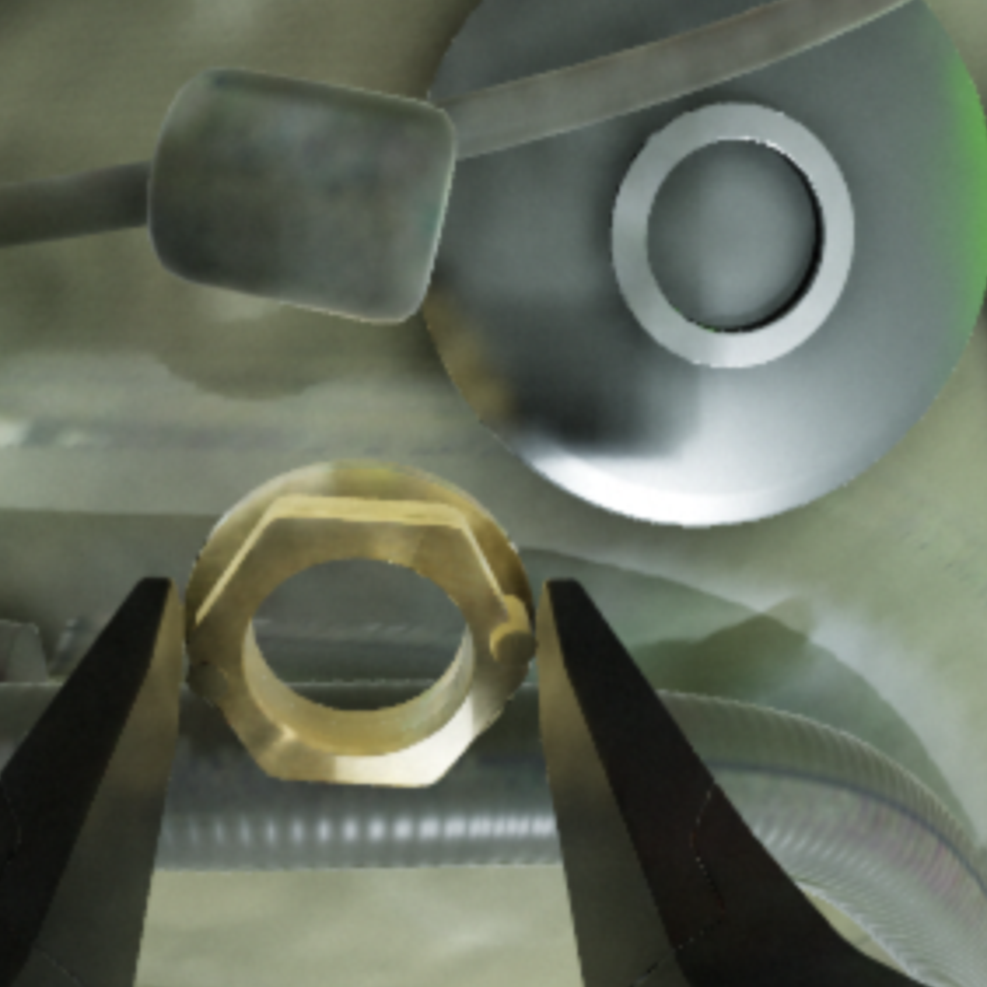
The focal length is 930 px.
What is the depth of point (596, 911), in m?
0.088
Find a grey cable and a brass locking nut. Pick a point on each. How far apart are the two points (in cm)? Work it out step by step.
Grey cable: pixel (274, 204), depth ≈ 7.1 cm
Brass locking nut: pixel (274, 526), depth ≈ 10.6 cm
Offset in the image plane ≈ 3.0 cm
Depth offset = 10.6 − 7.1 = 3.5 cm
Distance = √(offset in the image plane² + depth offset²) = √(3.0² + 3.5²) = 4.6 cm
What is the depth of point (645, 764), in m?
0.085
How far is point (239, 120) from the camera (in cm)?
7.1
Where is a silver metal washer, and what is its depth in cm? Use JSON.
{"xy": [638, 187], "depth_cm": 14.3}
